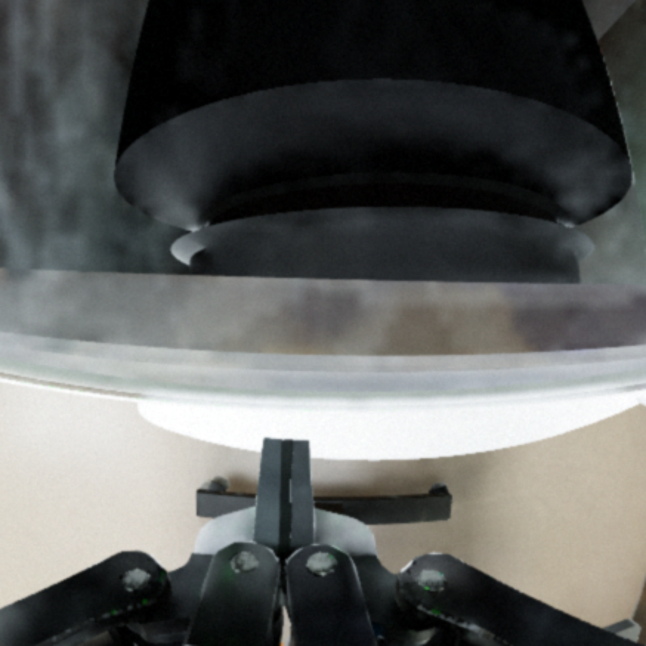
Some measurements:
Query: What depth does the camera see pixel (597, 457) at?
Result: About 43.6 inches
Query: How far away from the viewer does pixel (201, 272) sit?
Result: About 14.6 inches
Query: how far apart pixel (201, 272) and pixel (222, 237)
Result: About 2.0 inches
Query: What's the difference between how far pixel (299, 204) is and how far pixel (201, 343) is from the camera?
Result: About 5.3 inches
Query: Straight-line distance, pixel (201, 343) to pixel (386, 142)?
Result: About 7.6 inches
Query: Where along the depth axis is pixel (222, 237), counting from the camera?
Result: About 13.2 inches
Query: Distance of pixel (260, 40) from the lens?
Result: About 9.4 inches
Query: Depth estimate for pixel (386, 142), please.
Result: About 11.0 inches
